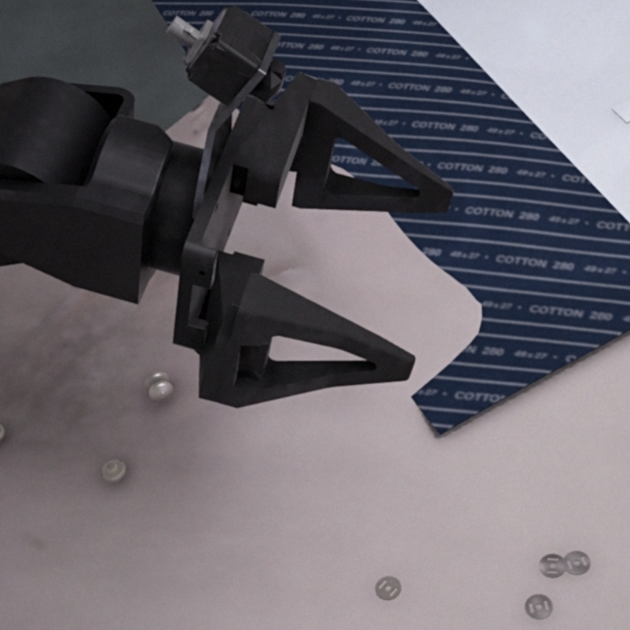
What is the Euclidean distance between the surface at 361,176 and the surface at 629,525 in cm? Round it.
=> 30 centimeters.
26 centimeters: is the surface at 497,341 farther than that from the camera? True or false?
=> True.
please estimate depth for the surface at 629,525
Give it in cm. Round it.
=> 57 centimeters.
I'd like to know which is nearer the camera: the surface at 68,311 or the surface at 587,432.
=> The surface at 587,432.
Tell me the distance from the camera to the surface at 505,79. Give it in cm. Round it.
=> 79 centimeters.
